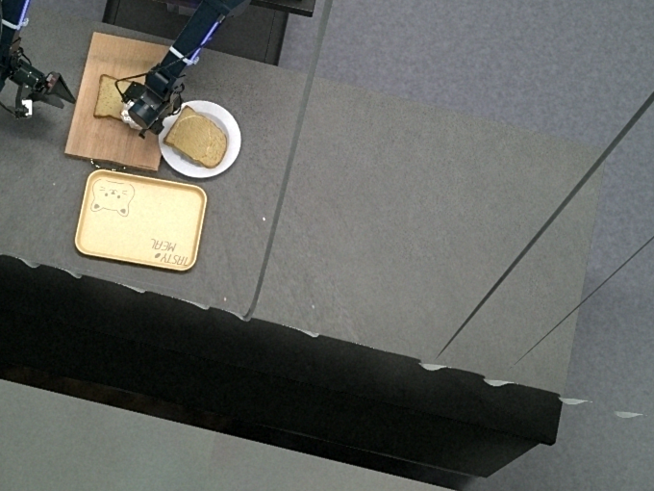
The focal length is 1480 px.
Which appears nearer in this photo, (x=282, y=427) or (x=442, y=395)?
(x=442, y=395)

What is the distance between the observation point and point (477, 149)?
3.756 metres

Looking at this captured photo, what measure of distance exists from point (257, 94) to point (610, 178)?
1408 millimetres

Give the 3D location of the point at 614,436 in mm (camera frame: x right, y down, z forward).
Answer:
(852, 567, 4406)

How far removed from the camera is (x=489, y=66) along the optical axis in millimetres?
4707

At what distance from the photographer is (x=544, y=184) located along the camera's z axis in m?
3.748

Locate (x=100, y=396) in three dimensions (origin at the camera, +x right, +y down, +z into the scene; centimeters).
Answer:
(-65.5, 43.5, 427.8)

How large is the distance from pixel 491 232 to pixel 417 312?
28.4 centimetres

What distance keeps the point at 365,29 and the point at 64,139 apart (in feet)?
4.497

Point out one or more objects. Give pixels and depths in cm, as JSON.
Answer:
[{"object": "yellow bear tray", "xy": [107, 195], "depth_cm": 361.4}, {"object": "wooden cutting board", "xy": [111, 51], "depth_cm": 370.8}, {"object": "bread slice", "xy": [198, 142], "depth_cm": 364.6}]

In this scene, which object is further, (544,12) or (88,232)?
(544,12)

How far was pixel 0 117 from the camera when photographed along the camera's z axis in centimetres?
364.5

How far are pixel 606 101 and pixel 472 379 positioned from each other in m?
1.477

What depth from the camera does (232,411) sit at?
4.146 m

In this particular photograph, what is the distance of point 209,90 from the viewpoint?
372.4cm

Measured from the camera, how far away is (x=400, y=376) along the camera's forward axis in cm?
356.7

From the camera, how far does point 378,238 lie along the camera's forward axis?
12.010 ft

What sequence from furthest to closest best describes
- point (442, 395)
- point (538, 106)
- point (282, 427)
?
point (538, 106) > point (282, 427) > point (442, 395)
